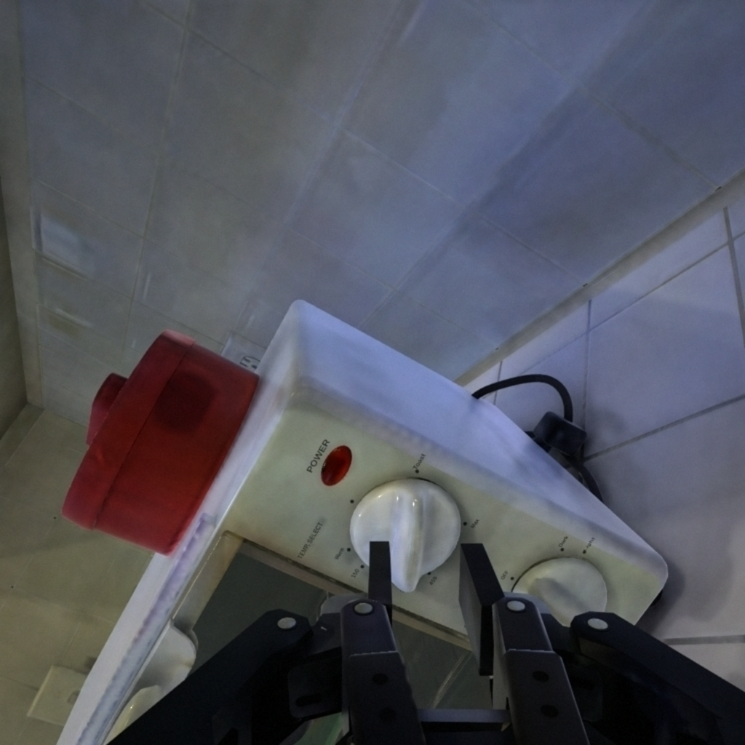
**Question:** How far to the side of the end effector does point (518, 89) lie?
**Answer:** right 7.1 centimeters

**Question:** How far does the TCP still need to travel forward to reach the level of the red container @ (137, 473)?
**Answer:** 9.1 centimeters

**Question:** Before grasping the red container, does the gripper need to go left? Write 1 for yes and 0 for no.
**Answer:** 1

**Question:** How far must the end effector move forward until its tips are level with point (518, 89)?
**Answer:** 18.0 centimeters

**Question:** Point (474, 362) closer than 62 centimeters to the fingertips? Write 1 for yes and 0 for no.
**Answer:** 1

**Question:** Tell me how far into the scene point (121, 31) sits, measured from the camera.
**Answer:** 37.0 centimeters

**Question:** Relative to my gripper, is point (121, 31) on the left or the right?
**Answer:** left

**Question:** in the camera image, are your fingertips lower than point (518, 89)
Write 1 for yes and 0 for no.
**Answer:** 1

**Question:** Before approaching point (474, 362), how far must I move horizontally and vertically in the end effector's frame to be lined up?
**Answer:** right 8.5 centimeters, up 2.3 centimeters

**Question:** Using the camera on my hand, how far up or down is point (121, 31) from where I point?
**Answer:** up 26.4 centimeters

